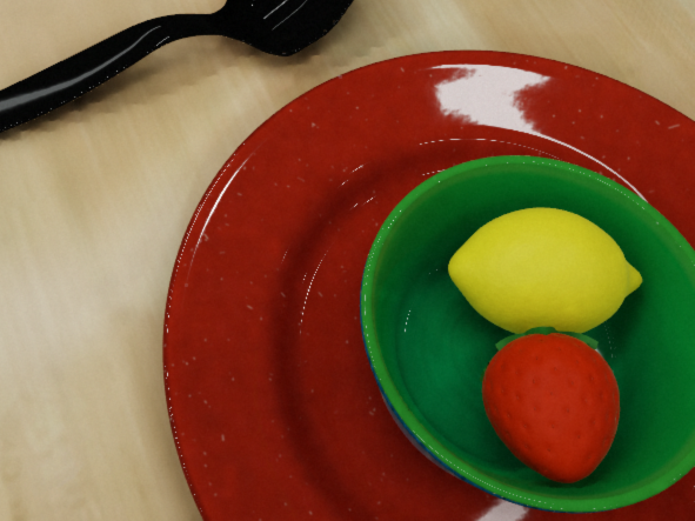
- Tell me if the red strawberry seen at (573, 406) would slide into a 0.9 inches opening without touching the sides. Answer yes or no.
= no
- How far is the yellow lemon seen at (523, 275) from where the picture was taken in inches? Number only.
= 11
- How far do you reckon the black spoon seen at (256, 18) is from the red strawberry seen at (573, 406) in inches? Number only.
= 9
